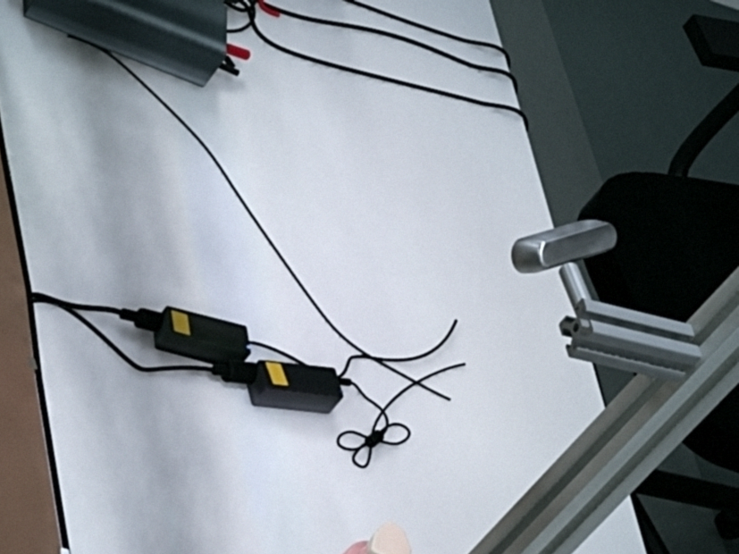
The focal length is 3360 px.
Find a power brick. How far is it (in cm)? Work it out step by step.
Position in the image: (222, 343)
Opposite edges: (161, 327), (251, 350)
Apparent size = sqrt((251 - 161)^2 + (350 - 327)^2) = 93 px
Actual size: about 10.0 cm
Depth = focal length * actual size / apparent size = 3360 * 10.0 / 93 = 361.3 cm
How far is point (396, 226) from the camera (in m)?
3.780
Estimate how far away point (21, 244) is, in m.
3.431
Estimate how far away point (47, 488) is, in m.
3.218
